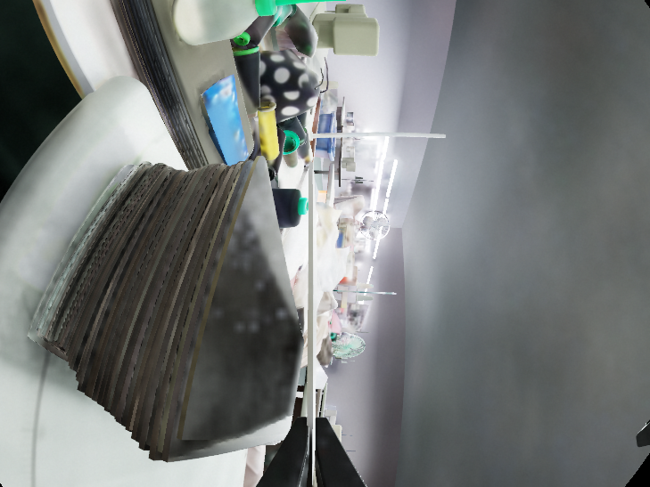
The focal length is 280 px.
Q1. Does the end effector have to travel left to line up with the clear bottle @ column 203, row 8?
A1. Yep.

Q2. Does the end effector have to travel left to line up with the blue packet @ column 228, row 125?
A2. Yep.

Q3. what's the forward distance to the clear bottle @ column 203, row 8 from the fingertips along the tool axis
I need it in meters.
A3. About 0.158 meters.

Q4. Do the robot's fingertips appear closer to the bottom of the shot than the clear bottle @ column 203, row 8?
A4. Yep.

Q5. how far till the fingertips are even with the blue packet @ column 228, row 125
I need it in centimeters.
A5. About 28.1 centimeters.

